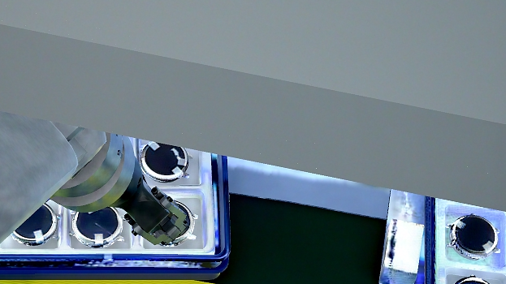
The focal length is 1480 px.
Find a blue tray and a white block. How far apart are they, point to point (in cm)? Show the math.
Blue tray: pixel (38, 273), depth ≈ 132.7 cm
White block: pixel (404, 267), depth ≈ 135.0 cm
Gap in the image plane ≈ 33.3 cm
Depth gap = 135.0 - 132.7 = 2.3 cm
Total distance = √(gap in the image plane² + depth gap²) = √(33.3² + 2.3²) = 33.4 cm
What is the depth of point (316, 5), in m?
0.564
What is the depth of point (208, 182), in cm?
134.7
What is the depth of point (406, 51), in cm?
55.6
